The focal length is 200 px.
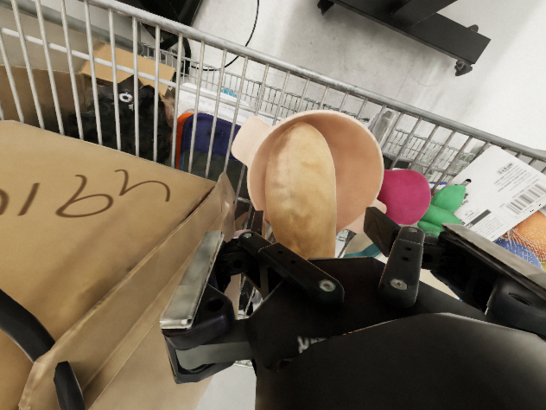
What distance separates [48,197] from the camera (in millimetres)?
133

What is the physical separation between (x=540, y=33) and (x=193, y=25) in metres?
1.257

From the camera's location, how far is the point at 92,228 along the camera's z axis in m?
0.120

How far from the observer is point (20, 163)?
15.2 centimetres

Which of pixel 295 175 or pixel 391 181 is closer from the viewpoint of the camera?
pixel 295 175

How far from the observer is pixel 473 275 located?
0.094m

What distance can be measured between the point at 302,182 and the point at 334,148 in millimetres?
80

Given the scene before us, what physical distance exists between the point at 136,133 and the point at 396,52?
0.963m

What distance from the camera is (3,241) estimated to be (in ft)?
0.324

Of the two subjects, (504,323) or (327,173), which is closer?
(504,323)

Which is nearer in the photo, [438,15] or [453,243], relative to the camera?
[453,243]

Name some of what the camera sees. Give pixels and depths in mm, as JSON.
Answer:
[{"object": "brown bread loaf", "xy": [303, 186], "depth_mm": 160}]

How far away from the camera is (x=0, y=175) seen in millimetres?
137

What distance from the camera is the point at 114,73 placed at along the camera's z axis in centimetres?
19.2

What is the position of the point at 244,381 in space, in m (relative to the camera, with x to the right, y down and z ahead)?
(-0.123, 0.770, 0.878)

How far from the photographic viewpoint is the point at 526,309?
67 millimetres

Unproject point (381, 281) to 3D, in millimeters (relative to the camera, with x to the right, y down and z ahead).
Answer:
(40, 29, 75)

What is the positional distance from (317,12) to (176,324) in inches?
39.15
